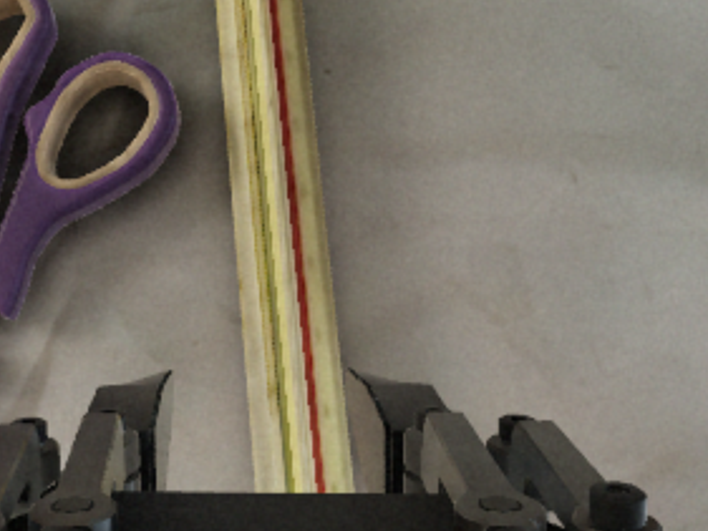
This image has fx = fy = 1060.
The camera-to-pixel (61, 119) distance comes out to 28.7cm.
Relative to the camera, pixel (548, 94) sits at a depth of 31.2cm.
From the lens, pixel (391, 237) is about 30.1cm away.
